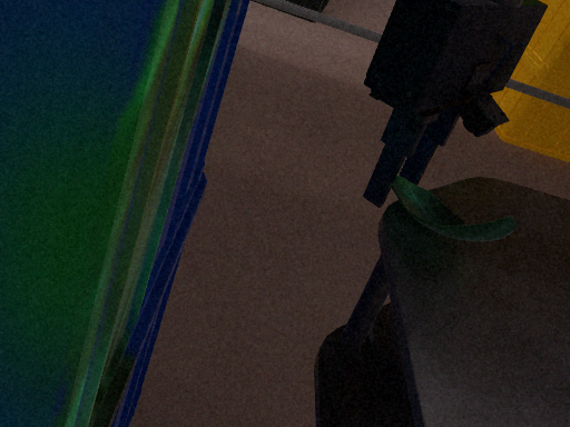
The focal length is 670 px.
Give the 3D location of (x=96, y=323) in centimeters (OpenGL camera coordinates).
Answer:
(-7.8, -4.5, -27.9)

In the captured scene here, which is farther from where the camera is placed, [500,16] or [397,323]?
[500,16]

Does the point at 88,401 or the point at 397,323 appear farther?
the point at 397,323

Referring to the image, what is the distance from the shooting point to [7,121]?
200mm

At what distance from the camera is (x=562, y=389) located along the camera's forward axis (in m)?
0.39

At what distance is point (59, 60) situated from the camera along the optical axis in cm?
18.8

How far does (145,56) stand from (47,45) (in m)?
0.03

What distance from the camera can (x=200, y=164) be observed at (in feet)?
1.92

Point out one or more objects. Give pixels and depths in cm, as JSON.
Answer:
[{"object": "green leaf", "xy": [435, 221], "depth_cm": 50.8}]

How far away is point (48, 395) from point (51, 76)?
0.441ft

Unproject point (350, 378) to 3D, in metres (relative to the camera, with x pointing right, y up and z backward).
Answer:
(0.054, -0.136, -0.556)

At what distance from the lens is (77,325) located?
249mm

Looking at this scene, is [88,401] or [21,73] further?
[88,401]

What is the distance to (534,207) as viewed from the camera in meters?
0.60

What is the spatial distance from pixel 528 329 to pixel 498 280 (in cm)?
4.9

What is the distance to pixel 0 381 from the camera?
25.7cm

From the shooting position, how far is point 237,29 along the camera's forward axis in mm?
522

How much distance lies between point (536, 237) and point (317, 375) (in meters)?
0.21
